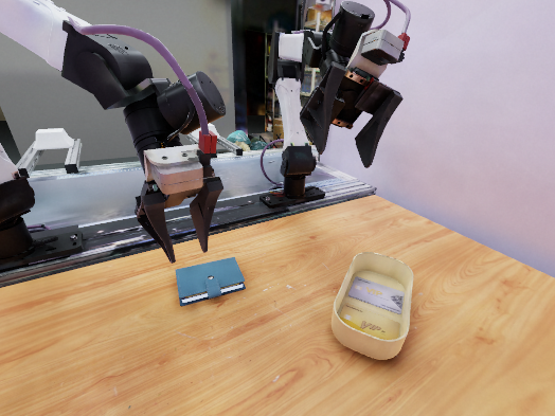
(1) is the card holder near (x=227, y=270) thinner than 20 centimetres across
A. Yes
B. No
Solution: A.
(2) Which is closer to where the photo was taken from, the card holder near (x=227, y=270) or the beige oval tray near (x=355, y=339)?
A. the beige oval tray
B. the card holder
Solution: A.
(3) Length of the straight line joining the grey card near (x=365, y=286) and the card holder near (x=227, y=270)?
A. 13.2 centimetres
B. 24.6 centimetres
C. 7.1 centimetres
Solution: B.
